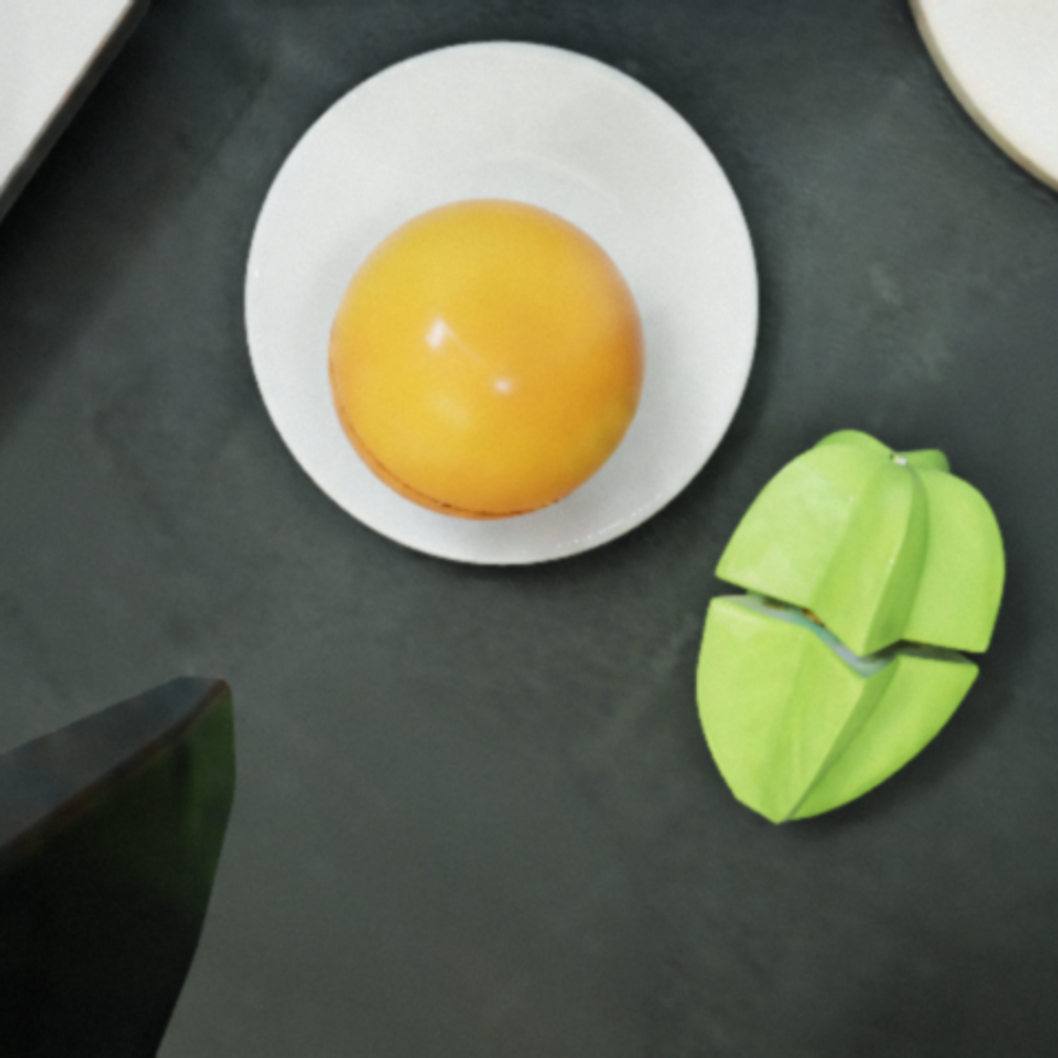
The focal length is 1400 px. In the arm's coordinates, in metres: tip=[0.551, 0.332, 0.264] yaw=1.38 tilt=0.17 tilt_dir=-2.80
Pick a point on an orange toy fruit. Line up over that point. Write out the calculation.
Orange toy fruit: pixel (521, 349)
Going straight down, the gripper lands at: (663, 479)
Offset right in the picture: about -0.025 m
Offset up in the picture: about 0.027 m
Picture right, in the arm's axes = (cos(yaw), sin(yaw)) = (cos(1.38), sin(1.38)) = (0.190, 0.982)
Picture up, in the arm's axes = (-sin(yaw), cos(yaw)) = (-0.982, 0.190)
Move = offset right * picture right + offset up * picture up = -0.025 * (0.190, 0.982) + 0.027 * (-0.982, 0.190) = (-0.031, -0.019) m
New position = tip + move = (0.551, 0.332) + (-0.031, -0.019) = (0.520, 0.313) m
Distance to move = sqrt((-0.031)^2 + (-0.019)^2) = 0.036 m
Lined up to begin with (within 0.02 m)? 0.036 >= 0.02, so no
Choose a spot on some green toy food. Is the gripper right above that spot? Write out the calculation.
Green toy food: pixel (845, 536)
Going straight down, the gripper lands at: (663, 479)
Offset right in the picture: about 0.033 m
Offset up in the picture: about -0.006 m
Picture right, in the arm's axes = (cos(yaw), sin(yaw)) = (cos(1.38), sin(1.38)) = (0.190, 0.982)
Picture up, in the arm's axes = (-sin(yaw), cos(yaw)) = (-0.982, 0.190)
Move = offset right * picture right + offset up * picture up = 0.033 * (0.190, 0.982) + (-0.006) * (-0.982, 0.190) = (0.012, 0.031) m
New position = tip + move = (0.551, 0.332) + (0.012, 0.031) = (0.563, 0.363) m
Distance to move = sqrt(0.012^2 + 0.031^2) = 0.033 m
Lined up (within 0.02 m)? 0.033 >= 0.02, so no
